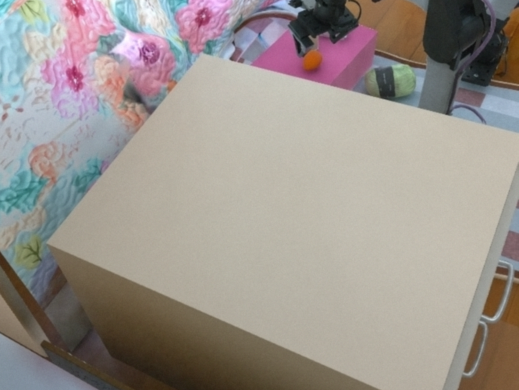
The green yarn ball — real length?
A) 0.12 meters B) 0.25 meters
A
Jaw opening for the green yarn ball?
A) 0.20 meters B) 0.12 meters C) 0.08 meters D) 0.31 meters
C
